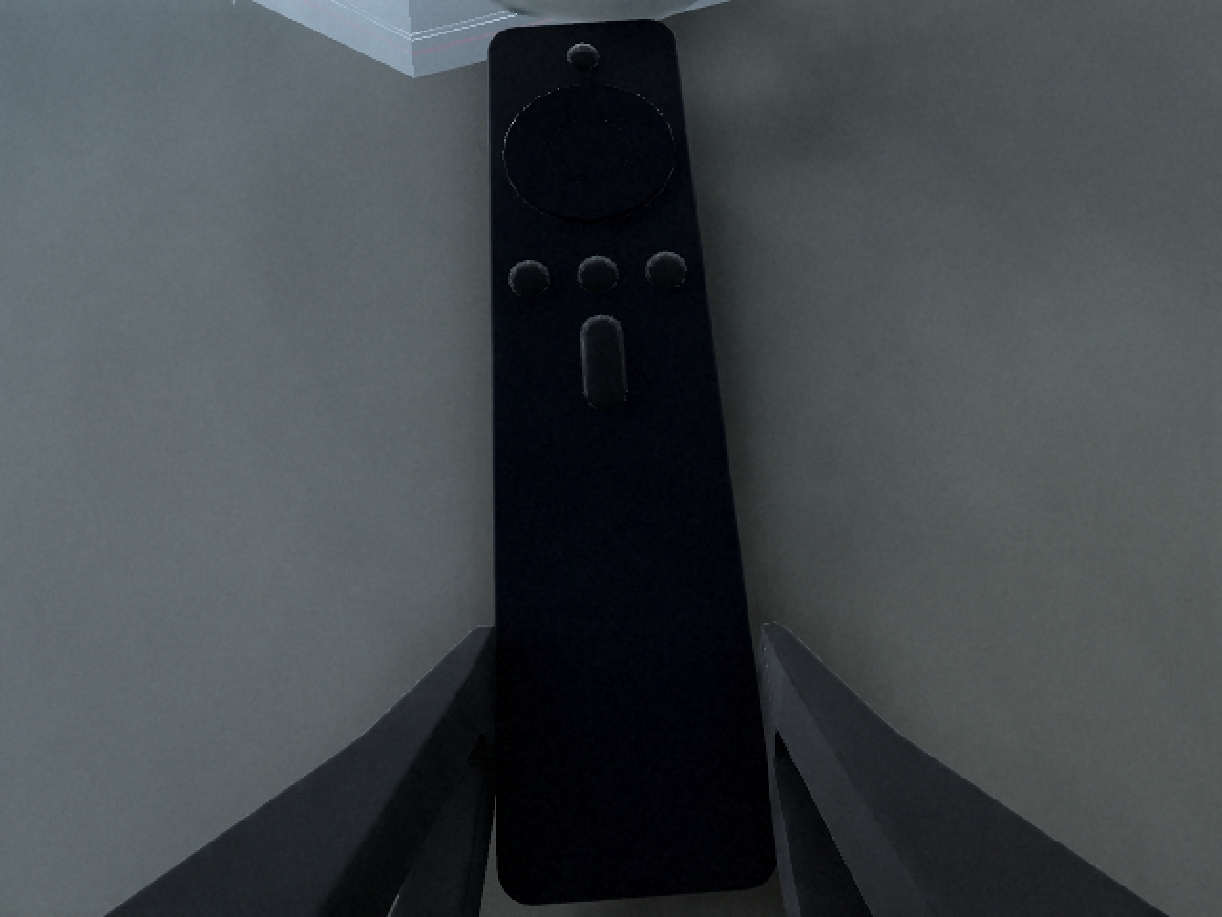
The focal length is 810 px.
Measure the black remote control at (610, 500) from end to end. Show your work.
True span ≈ 14.7 cm
Endpoints: (576, 23), (639, 897)
Span in pixels = √((639 − 576)² + (897 − 23)²) = 876 px
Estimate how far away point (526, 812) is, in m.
0.106
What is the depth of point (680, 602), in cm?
11.6
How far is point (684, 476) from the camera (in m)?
0.123
